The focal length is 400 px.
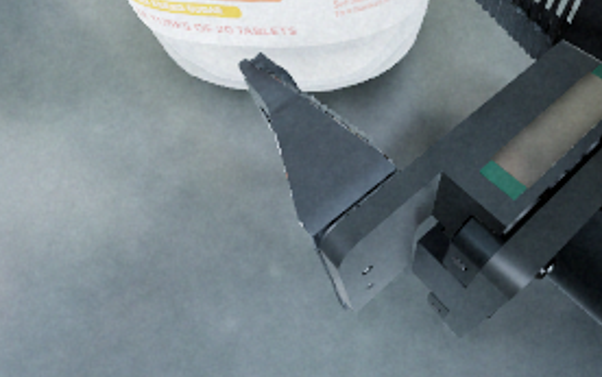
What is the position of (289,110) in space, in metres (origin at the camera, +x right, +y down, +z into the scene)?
(-0.001, -0.020, 0.099)

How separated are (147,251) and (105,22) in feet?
0.475

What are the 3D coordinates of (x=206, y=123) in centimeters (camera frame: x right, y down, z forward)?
(-4.2, -3.3, 19.9)

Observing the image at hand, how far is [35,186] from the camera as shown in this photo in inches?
7.86

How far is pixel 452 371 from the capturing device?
0.450ft

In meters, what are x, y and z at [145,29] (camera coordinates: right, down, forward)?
(-0.083, -0.091, 0.234)

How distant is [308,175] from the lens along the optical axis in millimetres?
79

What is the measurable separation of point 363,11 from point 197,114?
0.098 meters

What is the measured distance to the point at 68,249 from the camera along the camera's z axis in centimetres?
18.3

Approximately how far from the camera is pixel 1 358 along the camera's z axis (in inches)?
6.65

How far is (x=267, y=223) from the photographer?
0.172 m

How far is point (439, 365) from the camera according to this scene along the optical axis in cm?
13.9

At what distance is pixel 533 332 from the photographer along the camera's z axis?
137 millimetres

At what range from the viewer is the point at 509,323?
0.140 meters
